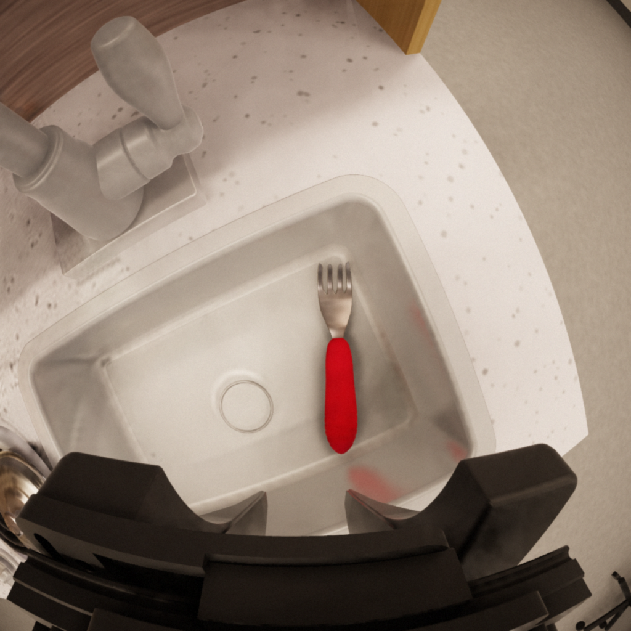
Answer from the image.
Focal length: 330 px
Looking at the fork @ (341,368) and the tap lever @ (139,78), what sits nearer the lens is the tap lever.
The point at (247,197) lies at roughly 15.7 centimetres from the camera.
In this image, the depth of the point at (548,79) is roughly 79.6 centimetres.
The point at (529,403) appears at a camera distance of 15.7 centimetres.
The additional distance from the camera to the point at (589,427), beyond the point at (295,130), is 62.0 centimetres.
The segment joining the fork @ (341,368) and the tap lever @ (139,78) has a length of 18.7 centimetres.
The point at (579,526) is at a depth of 77.3 centimetres.
